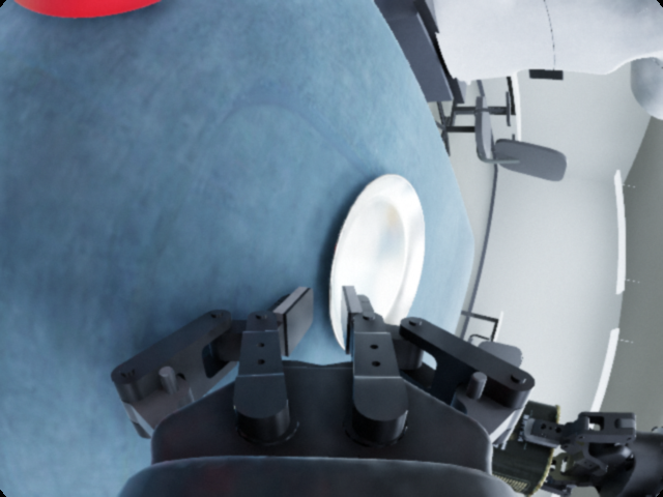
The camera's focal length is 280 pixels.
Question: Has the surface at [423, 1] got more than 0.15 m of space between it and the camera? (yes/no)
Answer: yes

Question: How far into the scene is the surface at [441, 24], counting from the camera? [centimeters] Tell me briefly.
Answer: The surface at [441, 24] is at a depth of 23.8 cm.

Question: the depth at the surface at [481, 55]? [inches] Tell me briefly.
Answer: The camera sees the surface at [481, 55] at a depth of 9.8 in.

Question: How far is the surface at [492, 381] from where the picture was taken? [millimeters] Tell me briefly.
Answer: Along the camera's viewing axis, the surface at [492, 381] is 68 mm out.

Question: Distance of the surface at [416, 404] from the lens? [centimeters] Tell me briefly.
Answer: The surface at [416, 404] appears at a camera distance of 6.3 cm.

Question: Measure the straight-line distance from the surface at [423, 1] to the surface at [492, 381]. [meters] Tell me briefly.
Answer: Measured in 3D, the distance from the surface at [423, 1] to the surface at [492, 381] is 0.344 m.

